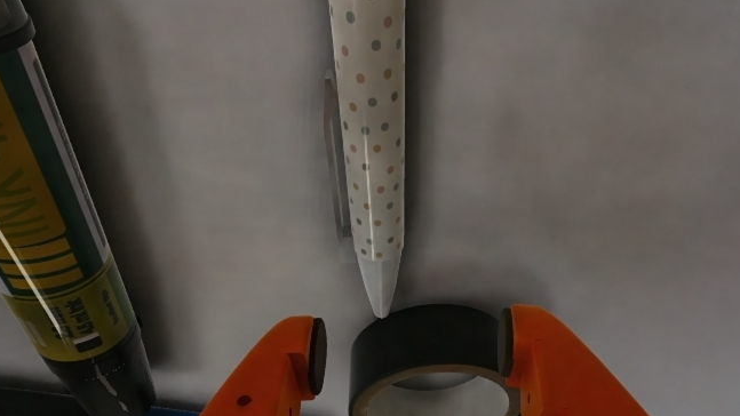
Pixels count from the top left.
From the tips of the fingers, how far forward along the approach axis is the tape at (416, 415)? Report lengths in inches. Digits only.
Answer:
1.0
From the tips of the fingers, how far forward along the approach axis is the white pen at (376, 90)? Report lengths in inches. Digits only.
Answer:
0.9
From the tips of the fingers, how far forward along the approach axis is the point at (550, 12)? Report lengths in inches. Digits only.
Answer:
1.3
From the tips of the fingers, how far forward along the approach axis is the point at (88, 161)? Report lengths in inches. Digits only.
Answer:
1.3
